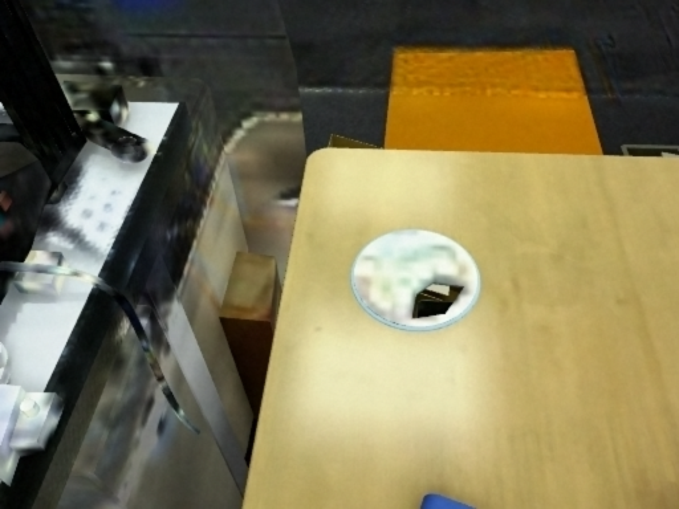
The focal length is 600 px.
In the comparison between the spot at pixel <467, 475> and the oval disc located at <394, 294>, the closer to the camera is the spot at pixel <467, 475>.
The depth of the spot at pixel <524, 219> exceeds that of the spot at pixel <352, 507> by 14 centimetres.
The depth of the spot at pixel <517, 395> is 38 centimetres.
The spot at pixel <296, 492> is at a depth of 34 centimetres.
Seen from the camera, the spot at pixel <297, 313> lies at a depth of 42 centimetres.
